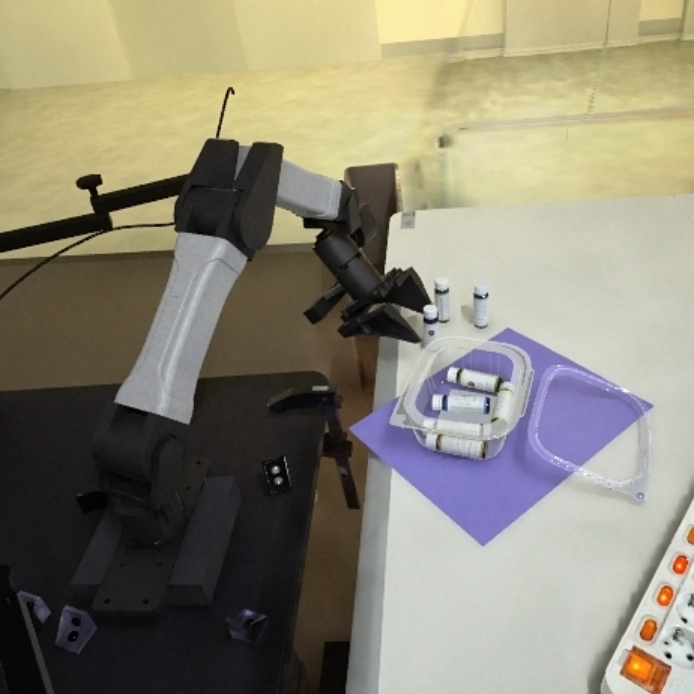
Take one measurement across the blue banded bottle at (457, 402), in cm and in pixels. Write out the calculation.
Physical span ≈ 7.7 cm
Opposite edges: (432, 401), (489, 405)
Span in the image = √((489 − 432)² + (405 − 401)²) = 57 px
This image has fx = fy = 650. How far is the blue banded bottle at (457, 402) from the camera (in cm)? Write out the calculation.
Distance from the camera = focal length × physical span ÷ span in the image = 650 × 7.7 ÷ 57 = 87.8 cm
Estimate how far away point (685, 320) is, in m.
1.030
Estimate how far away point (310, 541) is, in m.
1.623
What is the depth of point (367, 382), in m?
2.011
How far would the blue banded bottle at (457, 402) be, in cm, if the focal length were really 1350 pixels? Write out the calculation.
Distance from the camera = focal length × physical span ÷ span in the image = 1350 × 7.7 ÷ 57 = 182.4 cm
